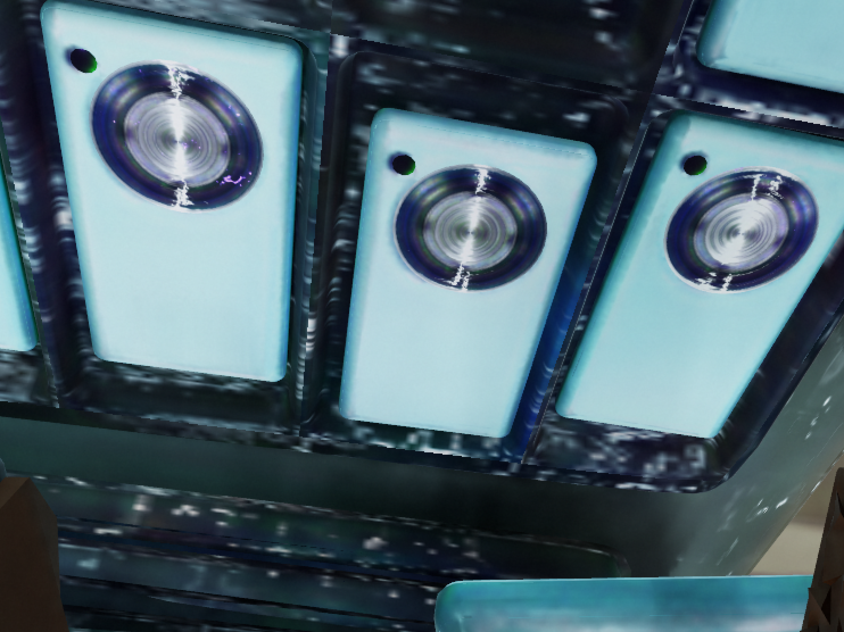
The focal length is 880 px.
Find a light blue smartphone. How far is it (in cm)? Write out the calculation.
Location: (131, 136)
Edges: (67, 183), (295, 195)
Size in pixels = √((295 − 67)² + (195 − 183)²) = 228 px
Actual size ≈ 5.5 cm
Depth = focal length × actual size / size in pixels = 880 × 5.5 / 228 = 21.2 cm
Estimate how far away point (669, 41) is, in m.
0.190
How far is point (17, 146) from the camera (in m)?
0.206
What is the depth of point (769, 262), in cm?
23.5
